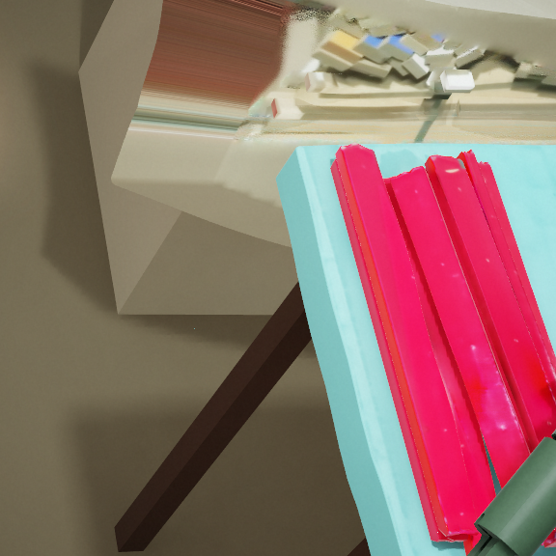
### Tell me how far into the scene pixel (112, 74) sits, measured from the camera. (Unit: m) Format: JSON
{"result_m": 3.55}

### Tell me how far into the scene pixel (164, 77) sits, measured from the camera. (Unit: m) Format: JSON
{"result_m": 3.06}

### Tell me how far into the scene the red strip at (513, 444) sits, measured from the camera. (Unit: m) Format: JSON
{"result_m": 2.36}

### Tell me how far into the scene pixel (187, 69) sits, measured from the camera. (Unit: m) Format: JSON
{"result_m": 3.01}

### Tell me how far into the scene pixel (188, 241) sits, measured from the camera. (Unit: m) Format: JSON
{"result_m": 3.33}

